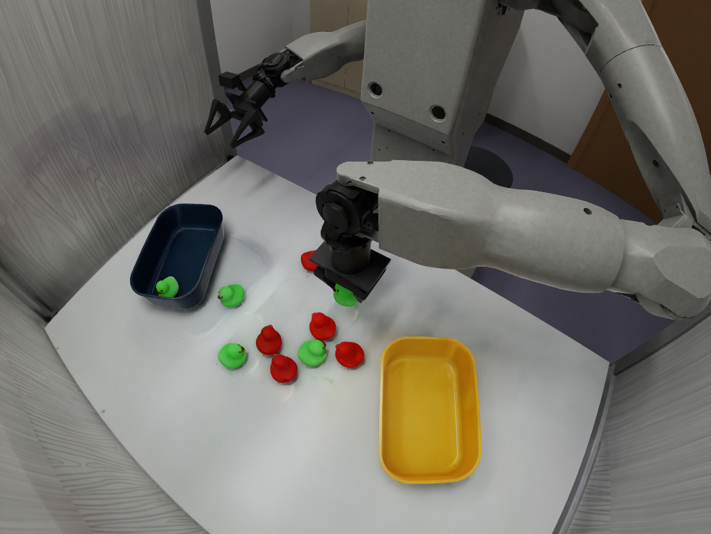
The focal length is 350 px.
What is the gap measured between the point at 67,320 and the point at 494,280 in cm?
169.3

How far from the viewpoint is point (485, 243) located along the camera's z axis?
1.124 feet

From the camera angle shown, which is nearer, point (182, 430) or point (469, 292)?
point (182, 430)

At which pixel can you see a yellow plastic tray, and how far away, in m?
(443, 370), 0.605 m

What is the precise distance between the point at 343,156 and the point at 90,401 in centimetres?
189.2

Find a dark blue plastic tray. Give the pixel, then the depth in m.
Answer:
[177, 250], 0.724 m

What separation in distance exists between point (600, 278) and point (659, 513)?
1.293 feet

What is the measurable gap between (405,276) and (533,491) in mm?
501

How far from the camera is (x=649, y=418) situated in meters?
0.44

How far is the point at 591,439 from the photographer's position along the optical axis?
57.6 centimetres

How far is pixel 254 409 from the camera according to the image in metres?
0.55

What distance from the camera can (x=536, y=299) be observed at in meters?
1.57

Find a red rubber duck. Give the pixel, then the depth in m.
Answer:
[346, 357], 0.591 m

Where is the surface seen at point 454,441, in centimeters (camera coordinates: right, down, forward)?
(17.0, 29.8, 53.1)

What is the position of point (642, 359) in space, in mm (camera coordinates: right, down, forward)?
(628, 202, 563)

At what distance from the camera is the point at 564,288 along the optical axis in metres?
0.34

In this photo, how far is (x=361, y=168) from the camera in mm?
375

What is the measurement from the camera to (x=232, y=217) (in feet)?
2.59

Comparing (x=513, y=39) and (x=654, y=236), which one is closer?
(x=654, y=236)

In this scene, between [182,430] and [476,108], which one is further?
[476,108]

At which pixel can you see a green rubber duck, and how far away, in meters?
(238, 354), 0.570 meters
